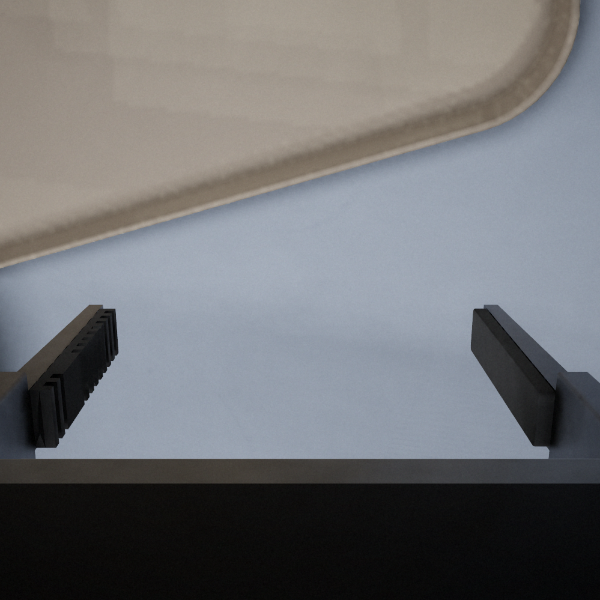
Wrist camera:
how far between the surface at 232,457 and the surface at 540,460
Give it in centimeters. 27.9 centimeters.
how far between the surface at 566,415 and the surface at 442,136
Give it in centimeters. 12.8 centimeters.
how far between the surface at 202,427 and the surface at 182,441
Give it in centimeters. 1.4 centimeters.
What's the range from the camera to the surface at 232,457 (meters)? 0.349 meters.
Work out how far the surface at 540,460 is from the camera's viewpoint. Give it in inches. 3.2 inches.
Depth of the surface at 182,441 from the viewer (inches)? 13.7 inches.
